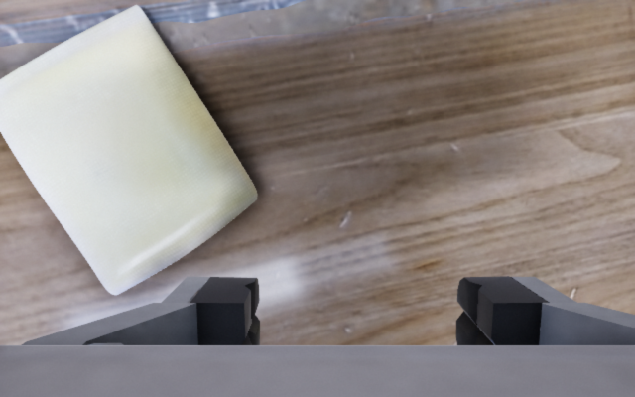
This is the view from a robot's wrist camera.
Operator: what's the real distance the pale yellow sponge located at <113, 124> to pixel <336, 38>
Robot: approximately 10.9 cm
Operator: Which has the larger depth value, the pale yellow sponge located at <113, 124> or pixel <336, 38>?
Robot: pixel <336, 38>
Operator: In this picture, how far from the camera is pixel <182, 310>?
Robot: approximately 6.7 cm
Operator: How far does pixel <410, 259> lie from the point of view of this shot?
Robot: approximately 20.7 cm
